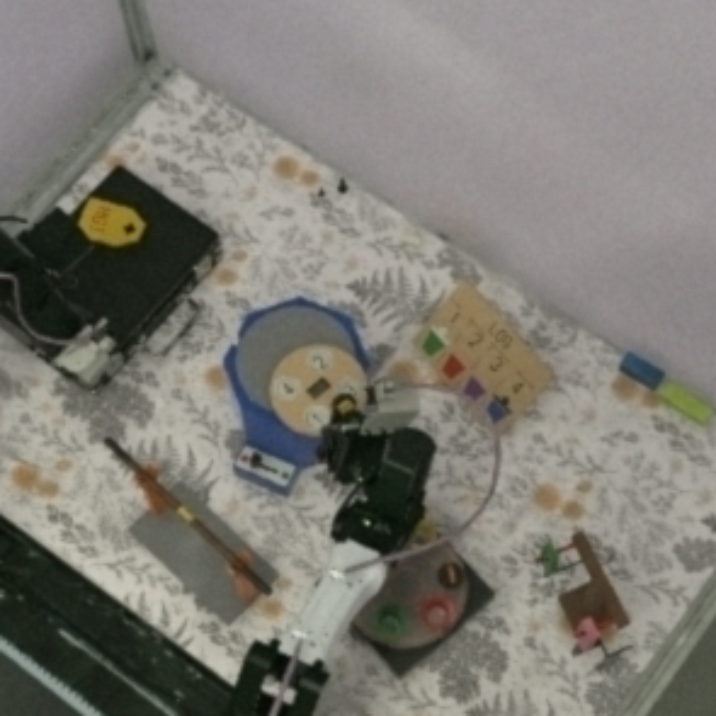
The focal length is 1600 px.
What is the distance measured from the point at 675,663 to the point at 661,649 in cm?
2.7

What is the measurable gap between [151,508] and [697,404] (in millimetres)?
779

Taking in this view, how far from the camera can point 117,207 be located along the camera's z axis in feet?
7.743

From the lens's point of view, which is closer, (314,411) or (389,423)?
(389,423)

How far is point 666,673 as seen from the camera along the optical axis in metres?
2.141

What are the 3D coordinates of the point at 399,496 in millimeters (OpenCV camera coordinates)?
(47, 158, 1829)

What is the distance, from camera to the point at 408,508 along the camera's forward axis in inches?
72.24

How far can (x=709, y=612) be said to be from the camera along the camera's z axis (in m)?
2.175

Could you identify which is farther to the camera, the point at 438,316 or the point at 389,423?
the point at 438,316

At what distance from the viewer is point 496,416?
2257mm

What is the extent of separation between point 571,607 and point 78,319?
754mm

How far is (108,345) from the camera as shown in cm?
190.3

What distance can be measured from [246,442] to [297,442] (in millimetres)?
106

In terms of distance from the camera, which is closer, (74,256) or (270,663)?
(270,663)

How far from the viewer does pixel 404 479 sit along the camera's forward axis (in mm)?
1812

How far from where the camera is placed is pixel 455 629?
2.123 metres

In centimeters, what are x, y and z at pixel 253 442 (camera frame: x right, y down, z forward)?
(-14.5, 11.8, 222.7)
